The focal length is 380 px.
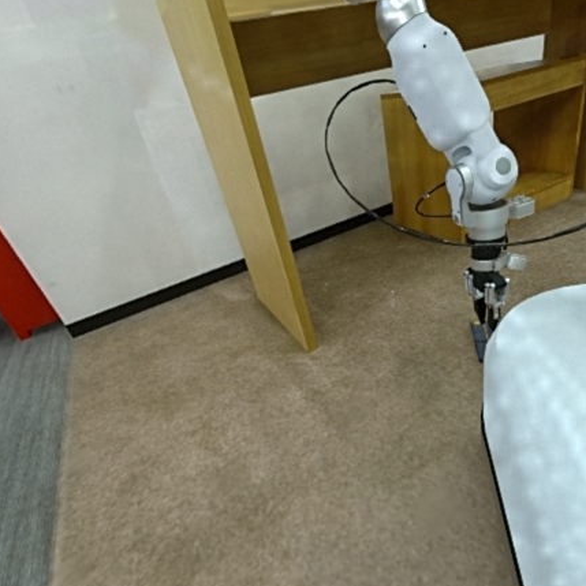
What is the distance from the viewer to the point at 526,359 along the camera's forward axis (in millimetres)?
387

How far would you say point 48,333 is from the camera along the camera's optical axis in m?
1.462

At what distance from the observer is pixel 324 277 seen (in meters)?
1.309

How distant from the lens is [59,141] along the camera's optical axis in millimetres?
1200

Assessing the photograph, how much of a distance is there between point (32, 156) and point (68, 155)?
0.277 feet

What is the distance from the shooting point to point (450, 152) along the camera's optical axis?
619mm

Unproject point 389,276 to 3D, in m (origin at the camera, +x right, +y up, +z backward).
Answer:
(0.330, 0.048, -1.201)

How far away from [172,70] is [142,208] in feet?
1.370

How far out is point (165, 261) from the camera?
141.4cm

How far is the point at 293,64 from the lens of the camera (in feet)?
3.545

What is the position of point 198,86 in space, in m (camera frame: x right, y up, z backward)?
(-0.187, 0.447, -0.907)

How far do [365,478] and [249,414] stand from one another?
30.4cm

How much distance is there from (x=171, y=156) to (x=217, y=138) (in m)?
0.433

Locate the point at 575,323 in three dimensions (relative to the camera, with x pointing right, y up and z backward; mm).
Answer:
(338, -36, -405)

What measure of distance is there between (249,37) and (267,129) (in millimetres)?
374

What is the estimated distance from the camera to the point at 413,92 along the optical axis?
0.589m

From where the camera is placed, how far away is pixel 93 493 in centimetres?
76.4

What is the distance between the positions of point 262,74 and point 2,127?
690 millimetres
